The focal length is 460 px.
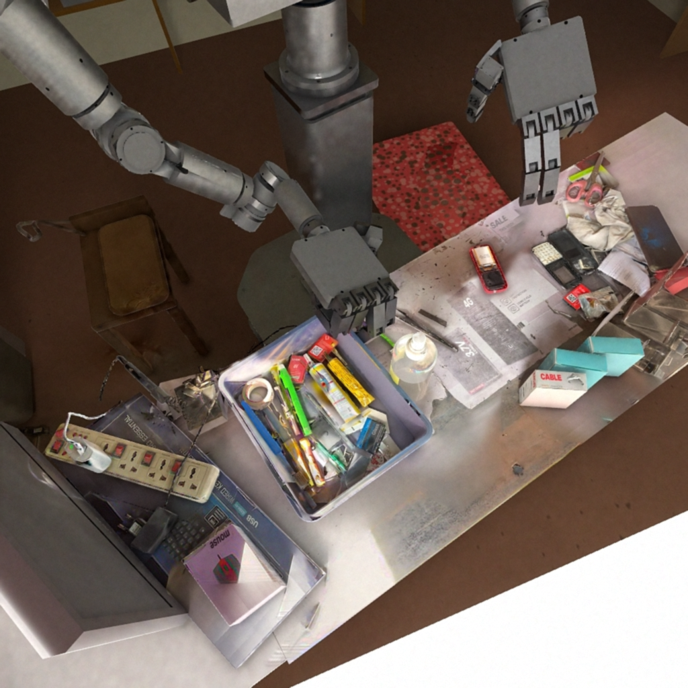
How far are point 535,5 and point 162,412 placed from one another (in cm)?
89.3

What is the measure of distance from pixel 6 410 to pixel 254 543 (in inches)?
51.94

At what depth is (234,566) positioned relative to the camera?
633mm

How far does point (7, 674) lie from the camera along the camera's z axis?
654 millimetres

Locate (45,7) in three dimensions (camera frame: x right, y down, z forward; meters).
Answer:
(-0.365, -0.411, 0.564)

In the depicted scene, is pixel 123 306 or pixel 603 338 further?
pixel 123 306

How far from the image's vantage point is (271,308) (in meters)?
1.361

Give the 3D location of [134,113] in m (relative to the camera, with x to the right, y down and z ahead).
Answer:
(-0.316, -0.349, 0.698)

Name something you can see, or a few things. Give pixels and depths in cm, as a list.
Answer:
- pink mouse carton (229, 584): 62.2 cm
- chair (136, 284): 144.3 cm
- beige power strip (125, 455): 73.2 cm
- black phone back shell (568, 244): 94.5 cm

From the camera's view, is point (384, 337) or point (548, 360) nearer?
point (548, 360)

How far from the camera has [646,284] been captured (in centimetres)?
88.4

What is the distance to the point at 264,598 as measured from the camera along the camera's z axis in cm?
61.3

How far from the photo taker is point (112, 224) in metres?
1.561

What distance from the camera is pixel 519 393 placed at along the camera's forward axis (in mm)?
807

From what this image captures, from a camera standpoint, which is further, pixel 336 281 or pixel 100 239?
pixel 100 239

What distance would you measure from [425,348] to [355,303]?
127 mm

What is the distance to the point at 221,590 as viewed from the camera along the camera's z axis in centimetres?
61.9

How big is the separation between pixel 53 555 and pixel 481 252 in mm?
849
